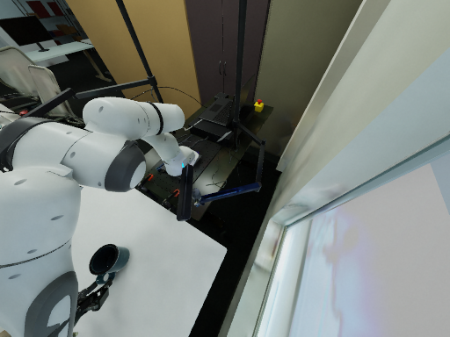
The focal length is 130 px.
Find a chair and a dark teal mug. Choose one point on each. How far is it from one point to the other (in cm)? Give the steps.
Chair: at (49, 80), depth ≈ 127.7 cm
Dark teal mug: at (108, 257), depth ≈ 59.1 cm
Gap in the image plane ≈ 172.1 cm
Depth gap = 127.7 - 59.1 = 68.6 cm
Total distance = √(gap in the image plane² + depth gap²) = √(172.1² + 68.6²) = 185.3 cm
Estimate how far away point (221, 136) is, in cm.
91.3
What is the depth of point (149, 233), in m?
0.659
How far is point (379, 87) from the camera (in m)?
0.344
